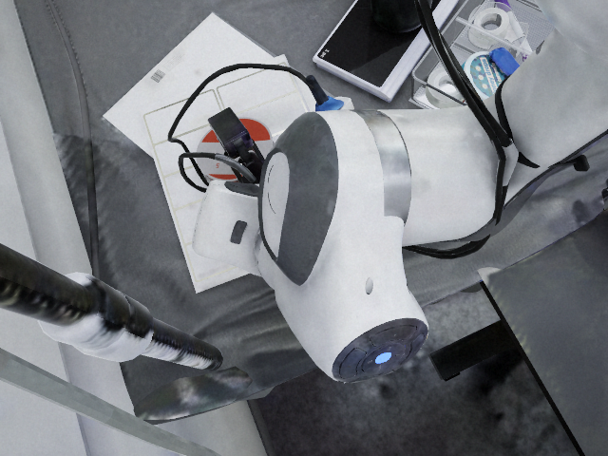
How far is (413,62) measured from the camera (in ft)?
2.137

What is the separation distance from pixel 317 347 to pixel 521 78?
0.660 feet

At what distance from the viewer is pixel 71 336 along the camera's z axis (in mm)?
249

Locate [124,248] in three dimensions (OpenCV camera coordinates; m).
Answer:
(-0.225, 0.026, 0.615)

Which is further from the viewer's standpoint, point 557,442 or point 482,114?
point 557,442

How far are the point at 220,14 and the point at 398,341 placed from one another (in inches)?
23.33

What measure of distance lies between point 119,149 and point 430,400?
3.082 ft

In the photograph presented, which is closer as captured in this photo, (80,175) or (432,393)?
(80,175)

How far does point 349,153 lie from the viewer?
28.0cm

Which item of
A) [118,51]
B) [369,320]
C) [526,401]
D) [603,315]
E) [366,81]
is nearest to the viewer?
[369,320]

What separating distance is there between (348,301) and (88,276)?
0.482ft

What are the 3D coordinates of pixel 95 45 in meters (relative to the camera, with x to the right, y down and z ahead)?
(-0.307, -0.269, 0.719)

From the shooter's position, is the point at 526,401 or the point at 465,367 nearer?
the point at 465,367

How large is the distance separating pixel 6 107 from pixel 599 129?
23.72 inches

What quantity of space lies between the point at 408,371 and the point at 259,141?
84.2cm

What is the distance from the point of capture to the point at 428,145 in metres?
0.301

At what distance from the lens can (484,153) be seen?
0.312 m

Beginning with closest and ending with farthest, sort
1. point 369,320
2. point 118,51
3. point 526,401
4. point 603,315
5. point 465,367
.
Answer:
1. point 369,320
2. point 603,315
3. point 118,51
4. point 465,367
5. point 526,401

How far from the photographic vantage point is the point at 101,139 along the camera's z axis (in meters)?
0.667

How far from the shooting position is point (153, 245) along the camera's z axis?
613 millimetres

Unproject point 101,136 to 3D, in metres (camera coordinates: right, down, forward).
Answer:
(-0.278, -0.126, 0.669)

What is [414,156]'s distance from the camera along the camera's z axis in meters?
0.295

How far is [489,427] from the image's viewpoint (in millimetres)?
1168
